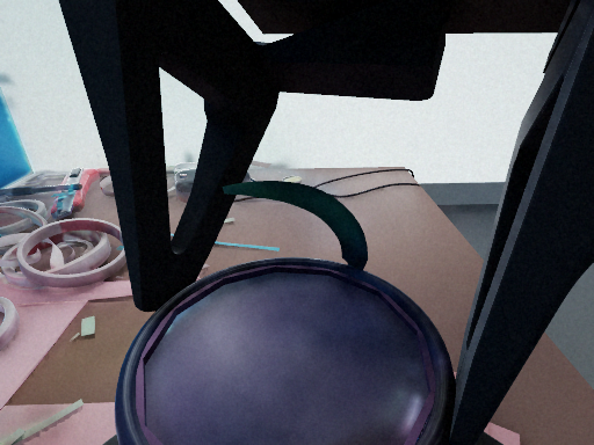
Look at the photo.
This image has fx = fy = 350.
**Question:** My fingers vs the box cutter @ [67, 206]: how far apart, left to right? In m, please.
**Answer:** left by 0.266 metres

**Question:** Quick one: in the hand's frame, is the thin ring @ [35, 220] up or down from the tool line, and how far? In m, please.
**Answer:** down by 0.021 metres

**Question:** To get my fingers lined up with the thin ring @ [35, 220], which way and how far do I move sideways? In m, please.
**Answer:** left by 0.291 metres

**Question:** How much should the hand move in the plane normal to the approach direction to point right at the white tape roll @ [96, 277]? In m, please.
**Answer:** left by 0.165 metres; down by 0.043 metres

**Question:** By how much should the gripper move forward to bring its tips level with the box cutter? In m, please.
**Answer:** 0.341 metres

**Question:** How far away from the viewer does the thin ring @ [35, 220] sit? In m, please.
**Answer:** 0.407 metres

